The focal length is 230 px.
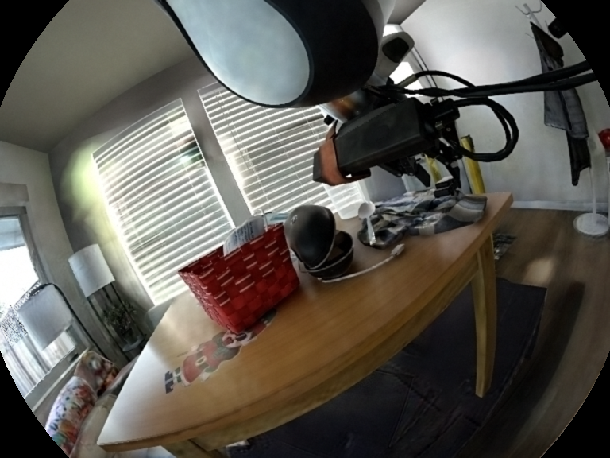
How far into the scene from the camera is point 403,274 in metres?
0.208

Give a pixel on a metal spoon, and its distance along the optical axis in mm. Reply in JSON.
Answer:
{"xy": [367, 208], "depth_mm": 431}

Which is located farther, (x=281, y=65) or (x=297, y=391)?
(x=297, y=391)

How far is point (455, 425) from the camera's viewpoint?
0.322 m

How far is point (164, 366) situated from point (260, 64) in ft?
1.047

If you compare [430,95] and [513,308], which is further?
[513,308]

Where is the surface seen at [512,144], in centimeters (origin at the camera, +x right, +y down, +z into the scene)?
(14.5, -5.9, 10.3)

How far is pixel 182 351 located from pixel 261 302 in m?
0.134

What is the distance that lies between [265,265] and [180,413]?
0.186m

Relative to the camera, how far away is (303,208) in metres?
0.309

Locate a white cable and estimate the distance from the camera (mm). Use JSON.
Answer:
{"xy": [399, 248], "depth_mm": 252}

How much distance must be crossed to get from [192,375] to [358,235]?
1.008 feet

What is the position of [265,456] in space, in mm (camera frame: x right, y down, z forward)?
(-122, 703, 442)

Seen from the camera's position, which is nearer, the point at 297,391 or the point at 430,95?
the point at 430,95

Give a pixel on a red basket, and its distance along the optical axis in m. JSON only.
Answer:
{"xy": [276, 287], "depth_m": 0.270}

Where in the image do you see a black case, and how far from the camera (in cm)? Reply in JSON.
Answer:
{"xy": [314, 245], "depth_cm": 24.2}

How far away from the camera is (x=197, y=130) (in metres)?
1.406

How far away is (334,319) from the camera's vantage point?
0.635 ft

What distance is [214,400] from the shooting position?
0.138 m

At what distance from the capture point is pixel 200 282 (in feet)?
0.694

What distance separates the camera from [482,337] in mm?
296
